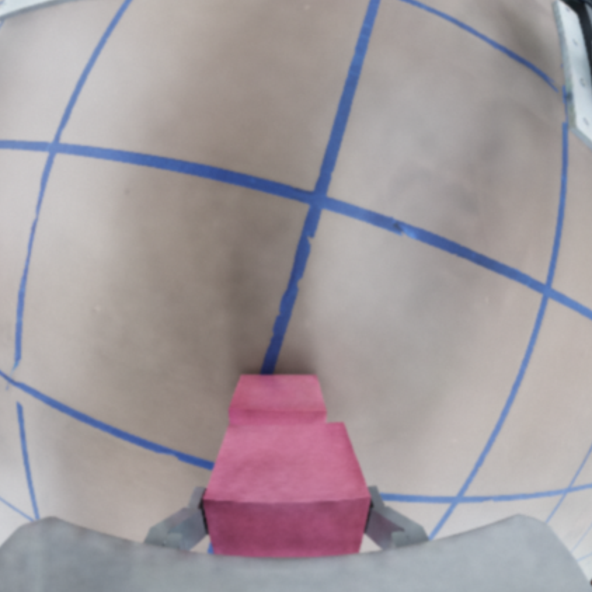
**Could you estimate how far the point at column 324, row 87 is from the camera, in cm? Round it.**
21 centimetres

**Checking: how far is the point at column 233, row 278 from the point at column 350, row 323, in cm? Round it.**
9 centimetres

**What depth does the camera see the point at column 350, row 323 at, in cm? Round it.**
24 centimetres

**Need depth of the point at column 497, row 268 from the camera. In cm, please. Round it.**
24 centimetres

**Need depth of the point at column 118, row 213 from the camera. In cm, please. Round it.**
22 centimetres

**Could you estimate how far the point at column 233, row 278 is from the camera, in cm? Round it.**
23 centimetres

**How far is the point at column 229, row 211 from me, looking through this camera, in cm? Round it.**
22 centimetres

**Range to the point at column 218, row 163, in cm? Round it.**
22 centimetres

